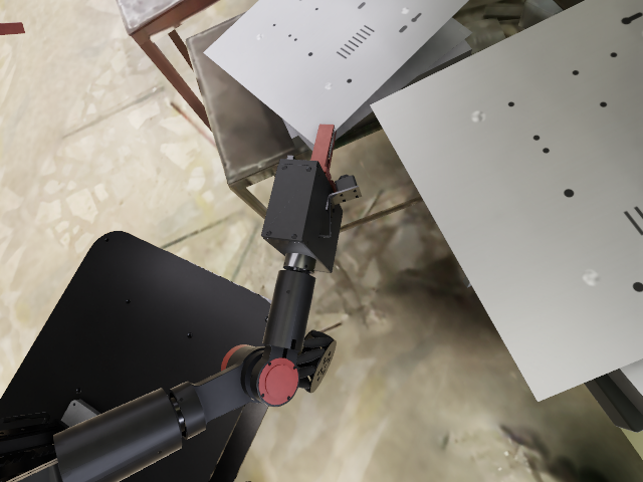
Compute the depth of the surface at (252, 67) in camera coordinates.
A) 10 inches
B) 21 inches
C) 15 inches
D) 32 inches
B) 21 inches
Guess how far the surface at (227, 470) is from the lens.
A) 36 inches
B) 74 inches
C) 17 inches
A) 36 inches
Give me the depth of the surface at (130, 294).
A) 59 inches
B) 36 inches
B) 36 inches
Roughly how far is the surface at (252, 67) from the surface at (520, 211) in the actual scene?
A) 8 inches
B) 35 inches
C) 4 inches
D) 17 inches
D) 17 inches
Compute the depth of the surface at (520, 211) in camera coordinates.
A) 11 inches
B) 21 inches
A) 11 inches
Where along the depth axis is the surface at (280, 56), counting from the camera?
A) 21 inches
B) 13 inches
A) 21 inches
